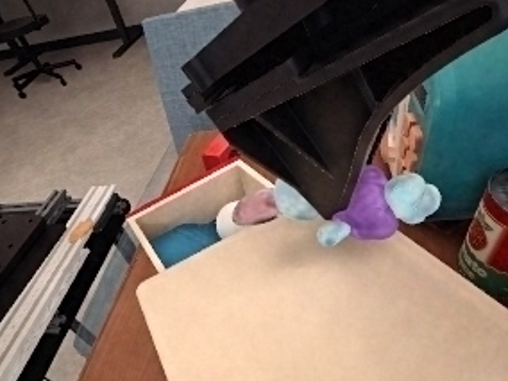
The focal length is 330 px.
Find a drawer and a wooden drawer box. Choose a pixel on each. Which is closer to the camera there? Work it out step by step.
Drawer: pixel (185, 204), depth ≈ 29.1 cm
Wooden drawer box: pixel (367, 355), depth ≈ 14.9 cm
Comparison: 14.9 < 29.1
Closer: wooden drawer box
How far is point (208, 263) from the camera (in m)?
0.20
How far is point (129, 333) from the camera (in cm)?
29.9
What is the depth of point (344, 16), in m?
0.09
